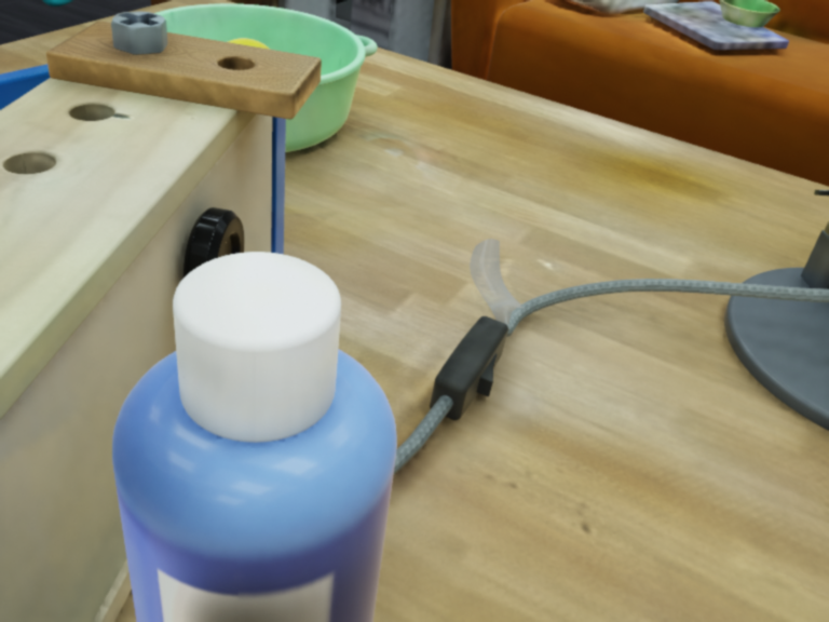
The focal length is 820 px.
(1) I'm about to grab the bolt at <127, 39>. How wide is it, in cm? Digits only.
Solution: 1.9
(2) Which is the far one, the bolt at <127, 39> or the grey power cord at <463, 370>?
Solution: grey power cord
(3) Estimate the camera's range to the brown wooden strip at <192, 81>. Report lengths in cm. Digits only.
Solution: 28.3
